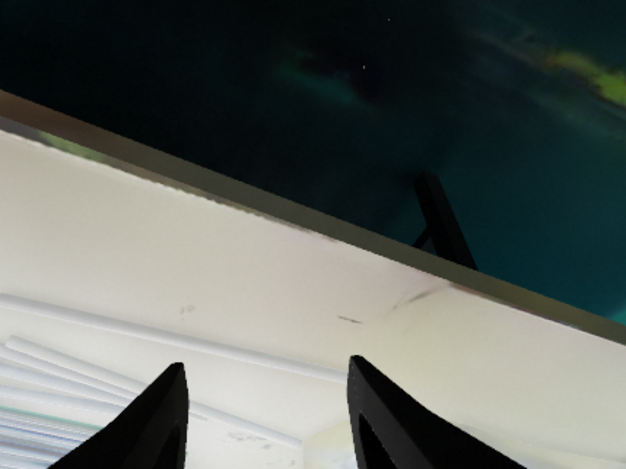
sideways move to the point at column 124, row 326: left 7.6 cm
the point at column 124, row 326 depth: 24.3 cm
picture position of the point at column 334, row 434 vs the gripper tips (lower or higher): lower
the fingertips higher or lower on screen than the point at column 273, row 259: lower
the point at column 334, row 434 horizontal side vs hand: right
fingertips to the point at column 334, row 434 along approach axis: 12.4 cm
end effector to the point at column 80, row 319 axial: 11.2 cm
